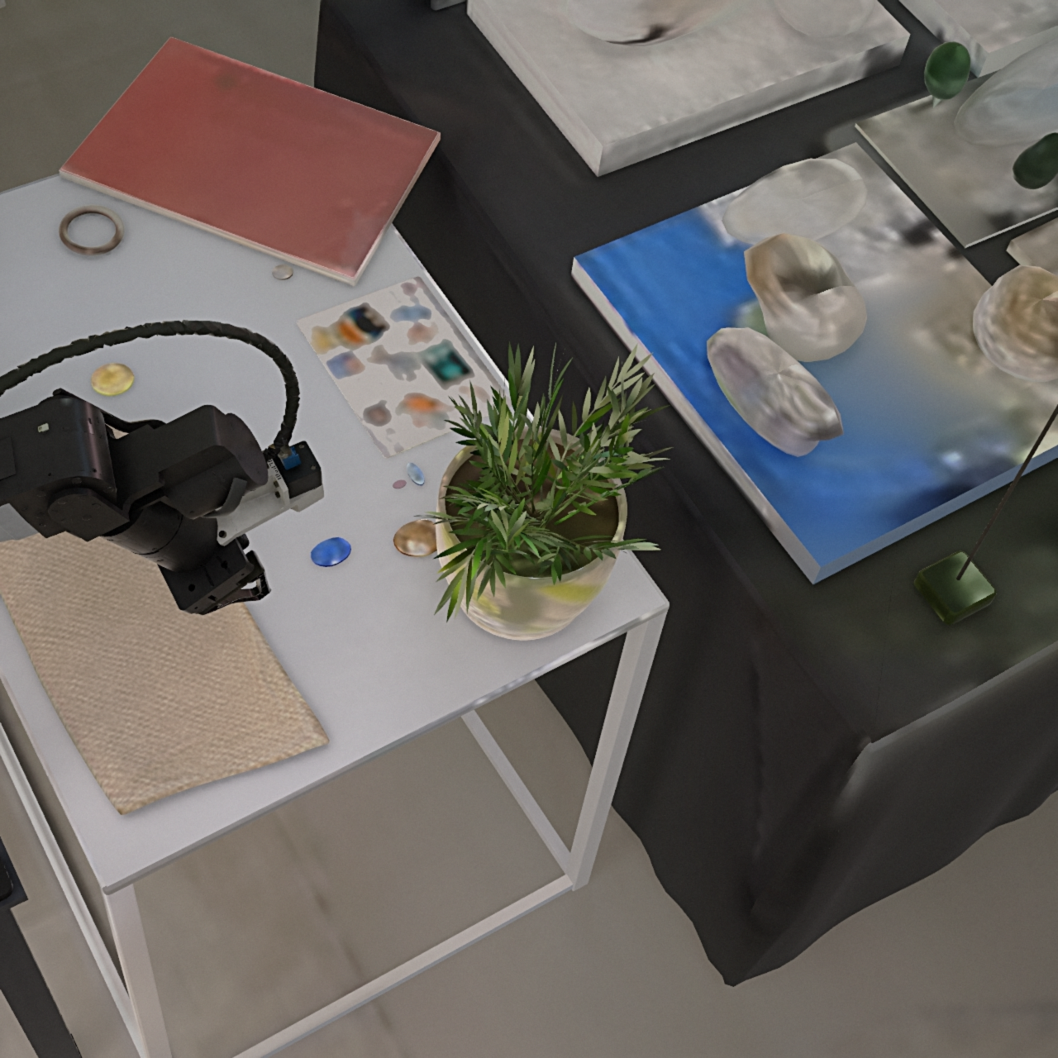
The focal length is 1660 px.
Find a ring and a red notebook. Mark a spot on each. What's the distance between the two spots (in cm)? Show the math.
Ring: pixel (120, 232), depth: about 190.4 cm
Red notebook: pixel (304, 187), depth: about 196.4 cm
Gap in the image plane: about 21.3 cm
Depth gap = 196.4 - 190.4 = 6.0 cm
Distance = sqrt(gap in the image plane^2 + depth gap^2) = sqrt(21.3^2 + 6.0^2) = 22.1 cm
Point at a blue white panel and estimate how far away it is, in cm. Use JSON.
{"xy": [949, 372], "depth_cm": 190.7}
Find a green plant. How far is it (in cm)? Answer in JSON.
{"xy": [508, 498], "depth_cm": 155.0}
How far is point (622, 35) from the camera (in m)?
2.077
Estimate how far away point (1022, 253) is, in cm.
204.8
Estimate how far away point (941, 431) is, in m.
1.860
